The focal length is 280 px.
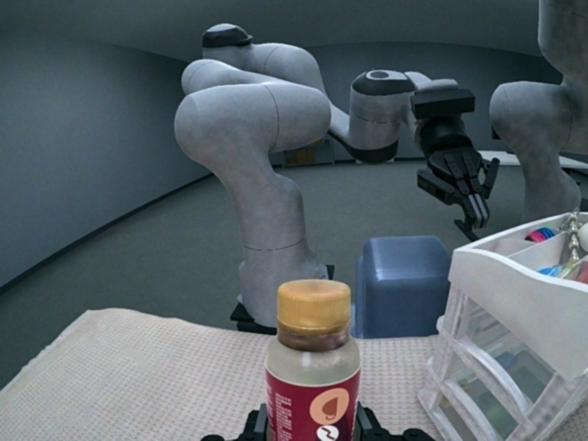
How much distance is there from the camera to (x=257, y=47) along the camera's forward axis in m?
0.571

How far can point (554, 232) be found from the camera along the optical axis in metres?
0.194

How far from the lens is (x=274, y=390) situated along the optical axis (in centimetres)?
12.6

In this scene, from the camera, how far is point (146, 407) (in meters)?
0.294

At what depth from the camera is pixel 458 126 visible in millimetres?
338

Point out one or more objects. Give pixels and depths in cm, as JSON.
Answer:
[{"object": "coffee bottle", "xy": [315, 406], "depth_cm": 11.7}]

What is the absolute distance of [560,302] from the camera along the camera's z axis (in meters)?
0.104

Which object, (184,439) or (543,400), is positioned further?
(184,439)

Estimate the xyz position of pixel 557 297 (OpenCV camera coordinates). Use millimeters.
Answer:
(150, 44, 107)

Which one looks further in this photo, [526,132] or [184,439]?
[526,132]

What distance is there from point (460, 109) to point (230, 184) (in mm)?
341

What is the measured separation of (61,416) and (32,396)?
0.095 m

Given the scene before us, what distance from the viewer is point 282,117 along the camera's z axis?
0.372 meters

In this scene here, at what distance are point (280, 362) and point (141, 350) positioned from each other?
16.25 inches

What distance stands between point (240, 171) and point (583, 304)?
37.5 cm

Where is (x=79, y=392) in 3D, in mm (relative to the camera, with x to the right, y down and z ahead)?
(-340, 273, 297)

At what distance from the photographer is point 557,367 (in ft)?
0.327

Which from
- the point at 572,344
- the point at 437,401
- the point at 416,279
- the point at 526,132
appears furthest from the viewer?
the point at 416,279
